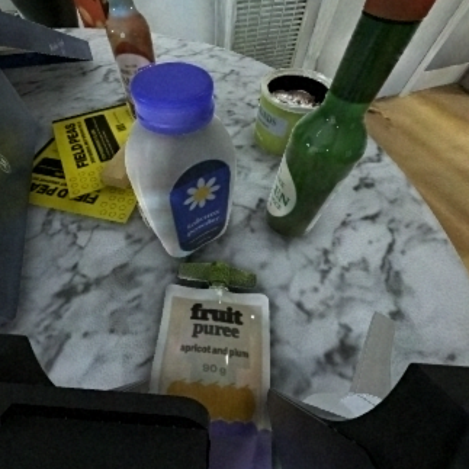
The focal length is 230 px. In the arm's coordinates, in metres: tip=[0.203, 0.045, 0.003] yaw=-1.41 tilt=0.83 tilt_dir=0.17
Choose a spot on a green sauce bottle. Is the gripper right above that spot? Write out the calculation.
Green sauce bottle: pixel (305, 177)
Where the gripper would land: (208, 388)
Error right in the picture ≈ 0.059 m
Error up in the picture ≈ 0.125 m
Picture right, in the arm's axes = (cos(yaw), sin(yaw)) = (cos(-1.41), sin(-1.41)) = (0.160, -0.987)
Picture up, in the arm's axes = (-sin(yaw), cos(yaw)) = (0.987, 0.160)
Move = error right × picture right + error up × picture up = 0.059 × (0.160, -0.987) + 0.125 × (0.987, 0.160) = (0.133, -0.038) m
Target = tip + move = (0.203, 0.045) + (0.133, -0.038) = (0.336, 0.007) m
Distance to move = √(0.133² + (-0.038)²) = 0.138 m
Lined up (within 0.02 m)? 0.138 ≥ 0.02, so no
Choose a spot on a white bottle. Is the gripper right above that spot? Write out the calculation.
White bottle: pixel (182, 166)
Where the gripper would land: (208, 388)
Error right in the picture ≈ -0.020 m
Error up in the picture ≈ 0.101 m
Picture right, in the arm's axes = (cos(yaw), sin(yaw)) = (cos(-1.41), sin(-1.41)) = (0.160, -0.987)
Picture up, in the arm's axes = (-sin(yaw), cos(yaw)) = (0.987, 0.160)
Move = error right × picture right + error up × picture up = -0.020 × (0.160, -0.987) + 0.101 × (0.987, 0.160) = (0.096, 0.036) m
Target = tip + move = (0.203, 0.045) + (0.096, 0.036) = (0.299, 0.081) m
Distance to move = √(0.096² + 0.036²) = 0.103 m
Lined up (within 0.02 m)? 0.103 ≥ 0.02, so no
